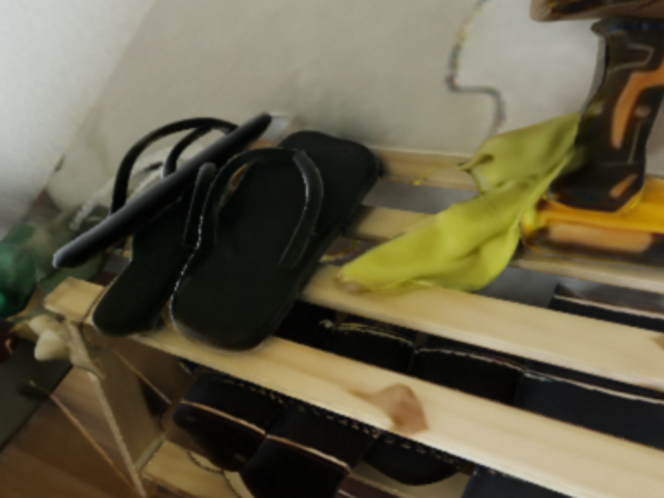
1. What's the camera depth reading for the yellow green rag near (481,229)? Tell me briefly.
49.5 cm.
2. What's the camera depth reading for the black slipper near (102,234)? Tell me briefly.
56.0 cm.
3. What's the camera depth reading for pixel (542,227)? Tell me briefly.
47.4 cm.
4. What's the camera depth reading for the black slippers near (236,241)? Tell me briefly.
54.5 cm.
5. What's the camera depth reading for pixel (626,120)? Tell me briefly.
45.4 cm.
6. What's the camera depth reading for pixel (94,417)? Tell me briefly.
85.4 cm.
